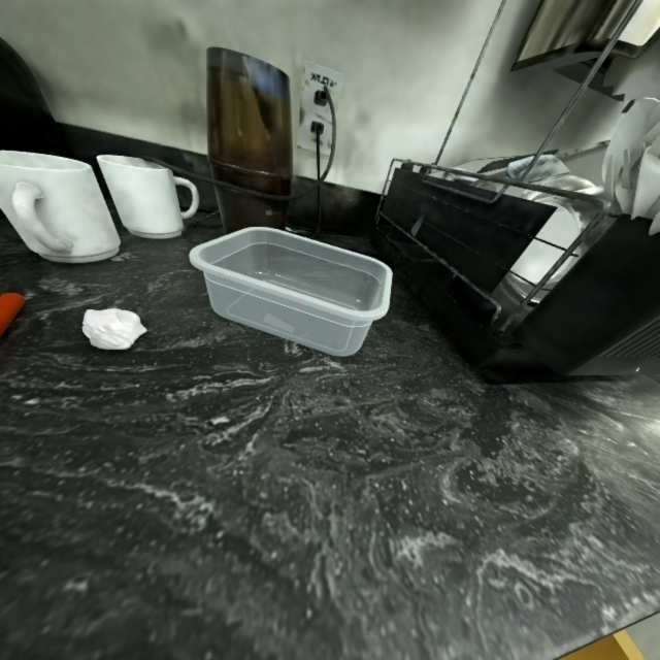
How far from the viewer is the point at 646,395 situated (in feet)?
0.883

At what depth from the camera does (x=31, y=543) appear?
93 mm

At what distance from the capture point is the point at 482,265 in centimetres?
24.0

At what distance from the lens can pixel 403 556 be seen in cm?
11.3

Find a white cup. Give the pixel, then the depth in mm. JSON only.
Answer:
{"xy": [48, 209], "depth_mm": 207}

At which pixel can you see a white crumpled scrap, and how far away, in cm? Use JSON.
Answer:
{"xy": [100, 324], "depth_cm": 16.7}

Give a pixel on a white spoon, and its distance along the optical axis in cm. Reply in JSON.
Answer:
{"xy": [648, 196], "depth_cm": 13.2}

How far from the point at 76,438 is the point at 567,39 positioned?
69.6cm

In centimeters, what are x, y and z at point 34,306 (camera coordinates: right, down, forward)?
(-25.8, -2.0, 18.8)

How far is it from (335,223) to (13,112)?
505 mm

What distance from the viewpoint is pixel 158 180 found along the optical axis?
28.9 centimetres

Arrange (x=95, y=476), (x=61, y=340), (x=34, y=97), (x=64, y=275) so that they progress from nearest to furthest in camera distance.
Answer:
(x=95, y=476), (x=61, y=340), (x=64, y=275), (x=34, y=97)

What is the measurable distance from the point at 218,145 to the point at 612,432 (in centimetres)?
52.1

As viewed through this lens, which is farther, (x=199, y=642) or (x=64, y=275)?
(x=64, y=275)

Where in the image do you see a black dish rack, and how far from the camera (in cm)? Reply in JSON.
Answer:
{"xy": [592, 326], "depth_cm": 15.6}

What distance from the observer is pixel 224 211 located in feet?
1.016

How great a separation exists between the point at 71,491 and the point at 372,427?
0.171m

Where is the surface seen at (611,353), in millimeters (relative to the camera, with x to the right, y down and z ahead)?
(212, 17, 162)

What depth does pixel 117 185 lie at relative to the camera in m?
0.275

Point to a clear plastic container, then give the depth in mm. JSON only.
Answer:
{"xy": [279, 303], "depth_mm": 183}

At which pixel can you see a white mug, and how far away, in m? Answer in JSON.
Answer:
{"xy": [138, 182], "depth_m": 0.277}

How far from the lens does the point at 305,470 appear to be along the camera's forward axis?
134 millimetres

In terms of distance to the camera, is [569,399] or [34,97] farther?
[34,97]
